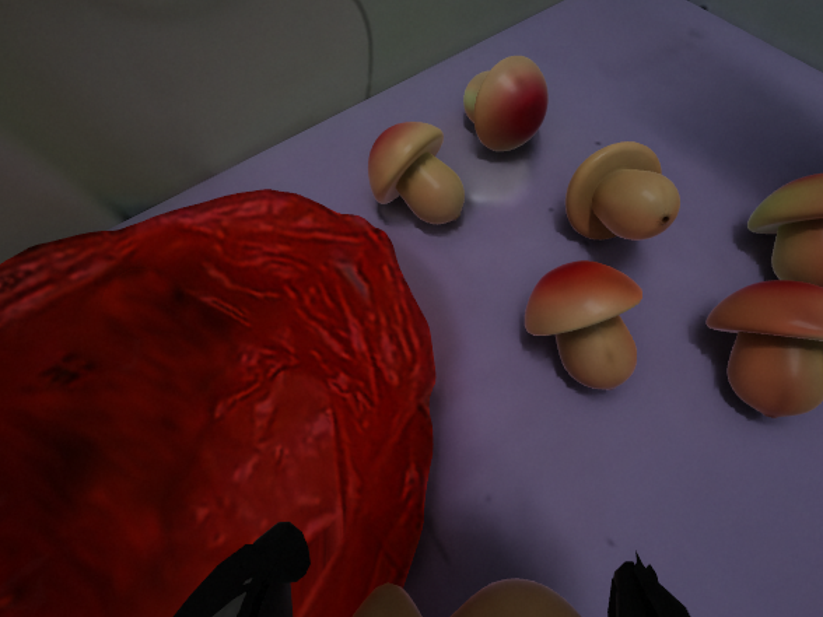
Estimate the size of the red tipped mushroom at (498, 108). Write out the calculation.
Actual span ≈ 6.0 cm
Opposite edges: (473, 121), (547, 84)
Span in the image = √((547 − 473)² + (121 − 84)²) = 83 px
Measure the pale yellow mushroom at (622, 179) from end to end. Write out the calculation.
Actual span ≈ 6.3 cm
Opposite edges: (622, 141), (622, 237)
Span in the image = 237 − 141 = 96 px
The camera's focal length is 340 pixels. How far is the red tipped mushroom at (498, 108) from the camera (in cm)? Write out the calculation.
Distance from the camera = focal length × actual span ÷ span in the image = 340 × 6.0 ÷ 83 = 24.6 cm
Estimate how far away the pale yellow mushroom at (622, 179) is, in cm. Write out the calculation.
Distance from the camera = focal length × actual span ÷ span in the image = 340 × 6.3 ÷ 96 = 22.3 cm
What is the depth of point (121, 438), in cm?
20.3
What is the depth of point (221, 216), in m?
0.193
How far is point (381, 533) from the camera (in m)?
0.168
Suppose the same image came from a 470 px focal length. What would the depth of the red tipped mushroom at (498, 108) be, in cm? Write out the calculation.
Distance from the camera = focal length × actual span ÷ span in the image = 470 × 6.0 ÷ 83 = 34.0 cm
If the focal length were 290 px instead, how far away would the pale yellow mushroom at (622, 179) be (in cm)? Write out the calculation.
Distance from the camera = focal length × actual span ÷ span in the image = 290 × 6.3 ÷ 96 = 19.0 cm
